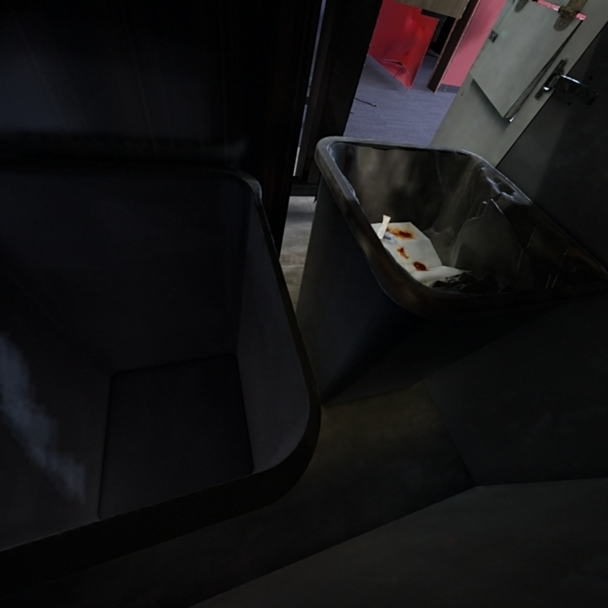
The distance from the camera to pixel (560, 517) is 0.375 m.
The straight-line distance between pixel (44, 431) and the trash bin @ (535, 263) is 0.865 m.
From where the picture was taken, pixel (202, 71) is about 0.331 m away.
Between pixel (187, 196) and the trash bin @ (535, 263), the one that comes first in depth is pixel (187, 196).
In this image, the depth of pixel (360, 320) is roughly 0.448 m.
